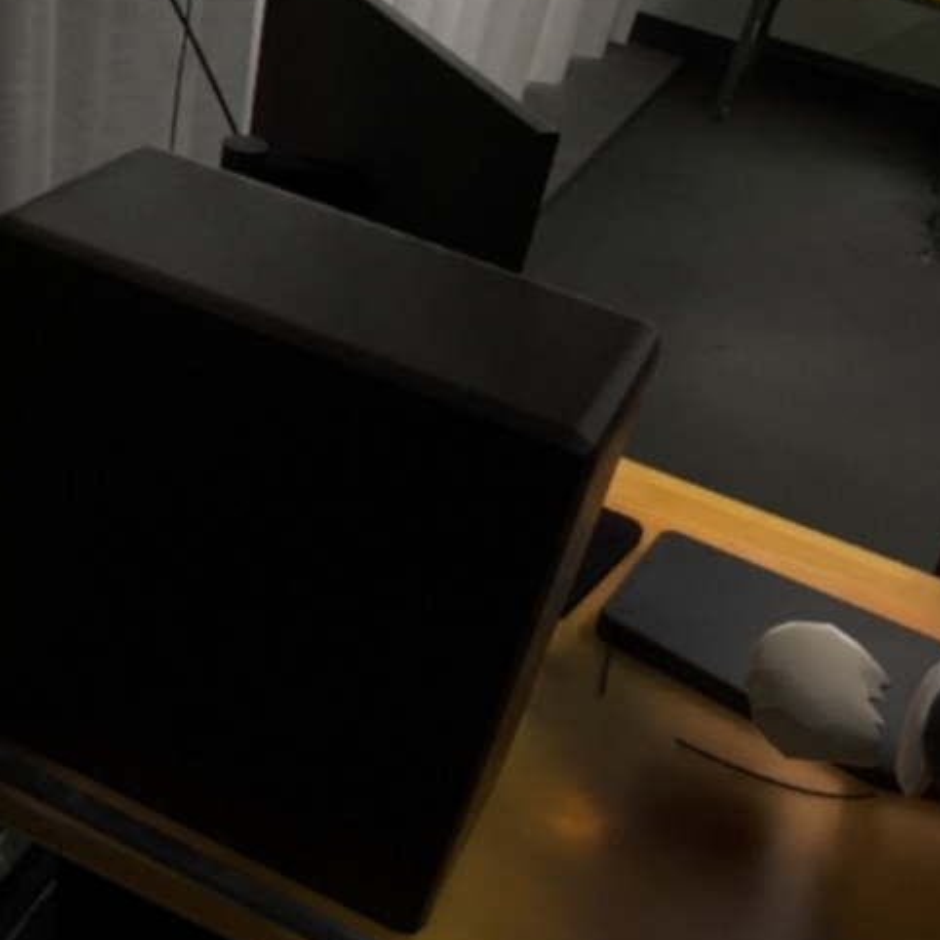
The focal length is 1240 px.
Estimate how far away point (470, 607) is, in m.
0.837
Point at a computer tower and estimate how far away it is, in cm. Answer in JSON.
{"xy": [168, 488], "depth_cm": 89.3}
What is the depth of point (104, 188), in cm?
91.6
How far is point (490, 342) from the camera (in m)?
0.834
